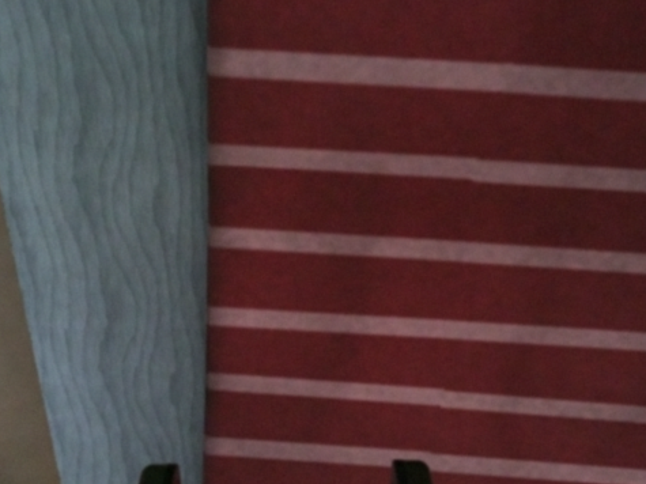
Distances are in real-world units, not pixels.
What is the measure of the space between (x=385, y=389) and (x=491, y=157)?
0.269ft

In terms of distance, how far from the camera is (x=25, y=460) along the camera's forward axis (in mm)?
365

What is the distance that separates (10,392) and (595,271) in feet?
0.816

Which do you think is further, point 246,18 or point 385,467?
point 385,467

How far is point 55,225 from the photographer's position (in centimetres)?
23.7

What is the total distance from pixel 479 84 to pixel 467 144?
17 millimetres

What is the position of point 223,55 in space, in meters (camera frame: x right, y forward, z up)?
(-0.026, 0.211, 0.048)

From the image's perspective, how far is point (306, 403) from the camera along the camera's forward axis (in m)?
0.260

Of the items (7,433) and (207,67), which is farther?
(7,433)

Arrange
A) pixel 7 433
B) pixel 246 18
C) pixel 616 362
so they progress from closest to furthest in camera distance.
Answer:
pixel 246 18, pixel 616 362, pixel 7 433

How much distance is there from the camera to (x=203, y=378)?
0.261 meters

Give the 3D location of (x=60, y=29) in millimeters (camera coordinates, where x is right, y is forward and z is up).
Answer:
(-69, 214, 56)

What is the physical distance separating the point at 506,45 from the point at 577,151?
37 mm

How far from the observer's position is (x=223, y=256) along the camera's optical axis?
0.779 feet

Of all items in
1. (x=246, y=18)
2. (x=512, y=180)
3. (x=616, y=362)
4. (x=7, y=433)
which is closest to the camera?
(x=246, y=18)

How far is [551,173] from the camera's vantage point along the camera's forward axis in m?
0.229

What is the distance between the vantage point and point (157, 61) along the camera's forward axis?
0.714 feet

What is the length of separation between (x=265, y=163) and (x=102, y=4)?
2.33 inches

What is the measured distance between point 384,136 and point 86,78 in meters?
0.082

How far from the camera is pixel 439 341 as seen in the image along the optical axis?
0.251m

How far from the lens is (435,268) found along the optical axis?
0.241 m

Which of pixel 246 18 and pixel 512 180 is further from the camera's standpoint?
pixel 512 180

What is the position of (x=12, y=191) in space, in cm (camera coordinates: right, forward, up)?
(-8.9, 23.2, 1.5)
